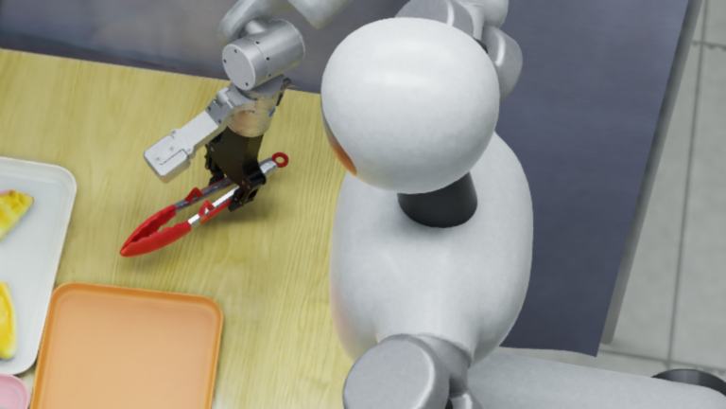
Straight-line distance, the point at <122, 165> to the point at <451, 152> (metres)?
=> Just about 0.93 m.
Compute the depth of the point at <527, 30> in camera coordinates. Answer in metres.
=> The camera is 3.68 m from the point at <527, 30>.
Quick one: the point at <545, 337> nearer the lens than the point at <451, 152>? Yes or no?
=> No.
How far apart, point to point, are the point at <327, 293> and the point at <267, 200> (metres)?
=> My estimate is 0.15 m.
How far is the point at <545, 337> from the point at <527, 30> (metres)?
=> 0.74 m or so.
What depth would a depth sensor at the camera report for the point at <267, 200> (metres)?
=> It's about 3.72 m away.
Give me the range from the camera to the point at <327, 293>. Answer in metres.
=> Its depth is about 3.66 m.
